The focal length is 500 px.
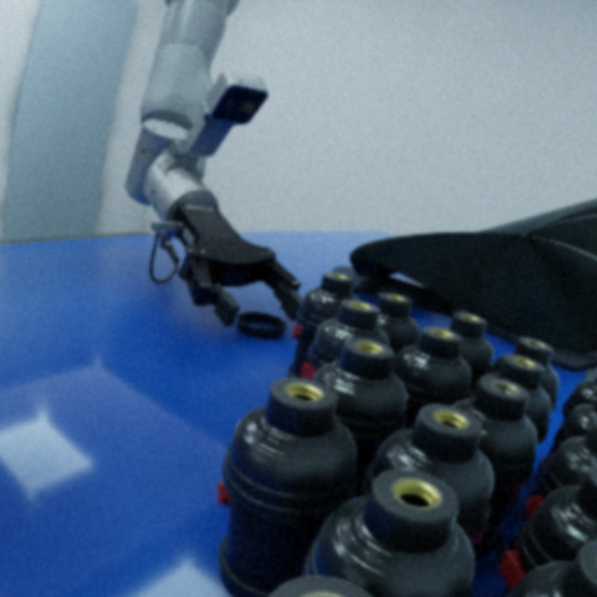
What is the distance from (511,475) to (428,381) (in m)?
0.062

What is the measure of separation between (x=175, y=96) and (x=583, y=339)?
541 millimetres

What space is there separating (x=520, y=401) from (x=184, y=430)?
0.526ft

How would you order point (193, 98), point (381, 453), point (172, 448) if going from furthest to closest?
point (193, 98)
point (172, 448)
point (381, 453)

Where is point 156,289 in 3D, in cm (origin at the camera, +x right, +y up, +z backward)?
(-13.5, 0.9, -45.7)

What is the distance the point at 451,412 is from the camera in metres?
0.139

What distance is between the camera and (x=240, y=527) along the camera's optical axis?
0.136 meters

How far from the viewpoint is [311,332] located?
0.291 meters

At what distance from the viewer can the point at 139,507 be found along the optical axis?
0.178 metres

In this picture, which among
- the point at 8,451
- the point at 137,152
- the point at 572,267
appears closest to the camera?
the point at 8,451

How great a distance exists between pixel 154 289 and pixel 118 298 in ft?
0.158

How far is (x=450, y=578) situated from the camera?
87 millimetres

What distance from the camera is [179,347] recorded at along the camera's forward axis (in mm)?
338

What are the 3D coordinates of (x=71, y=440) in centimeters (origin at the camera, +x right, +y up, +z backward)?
(-10.8, -6.3, -21.0)

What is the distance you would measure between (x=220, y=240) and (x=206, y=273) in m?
0.055

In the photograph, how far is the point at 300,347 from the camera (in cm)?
29.9

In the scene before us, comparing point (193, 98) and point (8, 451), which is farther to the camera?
point (193, 98)

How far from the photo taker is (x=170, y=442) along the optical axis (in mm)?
226

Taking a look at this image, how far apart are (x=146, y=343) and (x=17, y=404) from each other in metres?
0.117

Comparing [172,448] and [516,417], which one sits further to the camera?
[172,448]

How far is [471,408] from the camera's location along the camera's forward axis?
16.6cm

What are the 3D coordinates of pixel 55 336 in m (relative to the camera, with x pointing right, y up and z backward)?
(-0.169, -0.023, -0.315)

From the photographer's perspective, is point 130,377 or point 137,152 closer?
point 130,377
